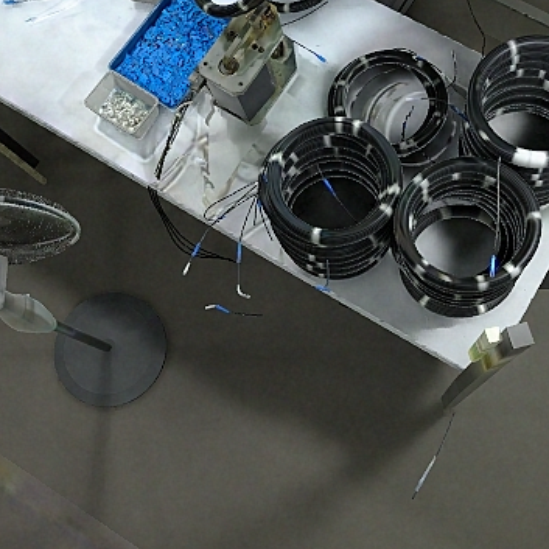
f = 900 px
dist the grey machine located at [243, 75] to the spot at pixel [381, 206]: 0.52m
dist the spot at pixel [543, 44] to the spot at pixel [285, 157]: 0.62m
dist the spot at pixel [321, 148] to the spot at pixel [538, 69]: 0.54m
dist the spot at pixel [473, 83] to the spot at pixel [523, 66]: 0.19m
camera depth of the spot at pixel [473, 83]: 1.90m
